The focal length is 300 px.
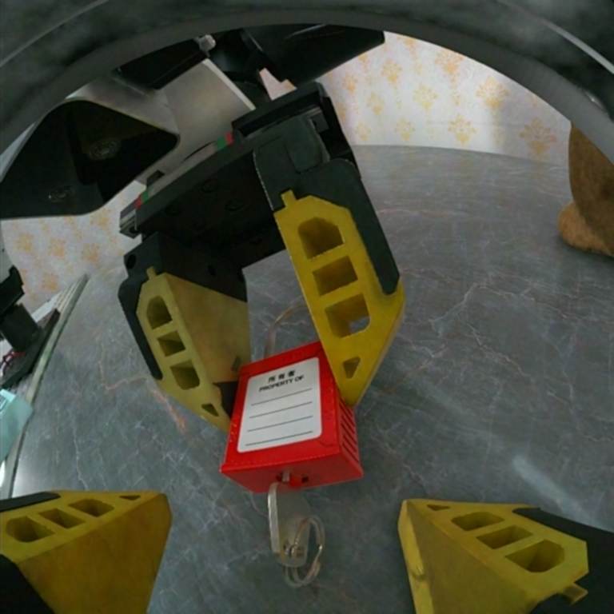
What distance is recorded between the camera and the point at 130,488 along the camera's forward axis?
12.4 cm

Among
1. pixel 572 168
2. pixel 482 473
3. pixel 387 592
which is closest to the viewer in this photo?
pixel 387 592

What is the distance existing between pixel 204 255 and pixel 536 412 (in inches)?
6.13

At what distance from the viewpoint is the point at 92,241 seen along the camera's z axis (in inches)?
23.32

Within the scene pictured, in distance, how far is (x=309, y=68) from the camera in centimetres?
11.9

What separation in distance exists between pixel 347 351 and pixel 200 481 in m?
0.101

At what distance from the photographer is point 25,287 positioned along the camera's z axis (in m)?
0.534

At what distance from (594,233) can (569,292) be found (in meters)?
0.051

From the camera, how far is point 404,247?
0.225 m

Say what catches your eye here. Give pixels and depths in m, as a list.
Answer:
- silver key [292, 515]: 0.066 m
- red padlock [273, 428]: 0.082 m

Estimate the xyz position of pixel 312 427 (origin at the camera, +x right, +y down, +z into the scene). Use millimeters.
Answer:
(1, 33, 77)

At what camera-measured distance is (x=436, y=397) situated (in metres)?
0.120

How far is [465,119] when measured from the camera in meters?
0.379

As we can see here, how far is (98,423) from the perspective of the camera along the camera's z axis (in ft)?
0.561

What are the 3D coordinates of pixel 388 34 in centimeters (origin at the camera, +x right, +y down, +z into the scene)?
(15.1, -50.1, 37.9)

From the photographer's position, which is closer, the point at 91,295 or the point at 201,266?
the point at 201,266

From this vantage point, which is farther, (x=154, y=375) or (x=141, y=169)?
(x=154, y=375)

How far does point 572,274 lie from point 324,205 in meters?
0.179
